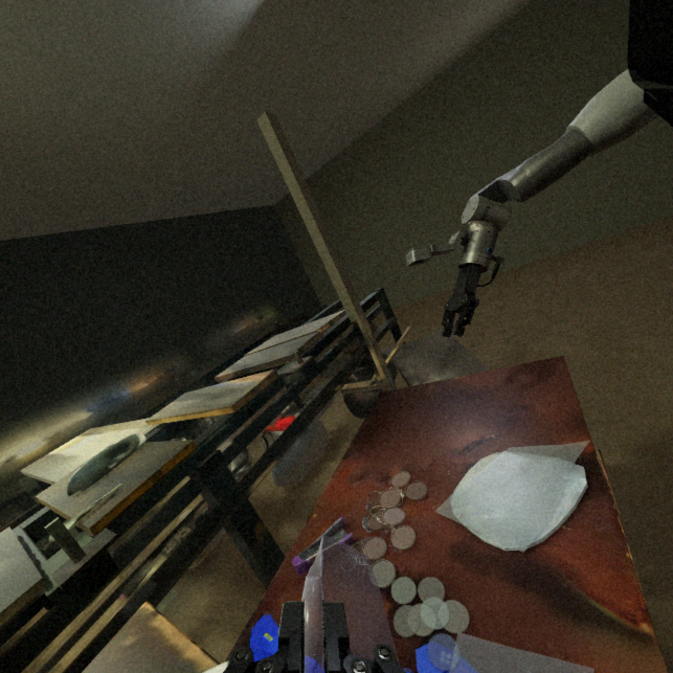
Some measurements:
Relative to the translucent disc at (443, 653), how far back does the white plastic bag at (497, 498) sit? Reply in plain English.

From the camera, the white plastic bag at (497, 498) is more distant than the translucent disc at (443, 653) by 156 mm.

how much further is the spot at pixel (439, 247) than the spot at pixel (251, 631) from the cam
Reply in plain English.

Relative to the spot at pixel (251, 631), the spot at pixel (439, 247) is further back by 221 mm.

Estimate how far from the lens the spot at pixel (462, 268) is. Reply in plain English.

The spot at pixel (462, 268) lies at roughly 690 mm from the camera.

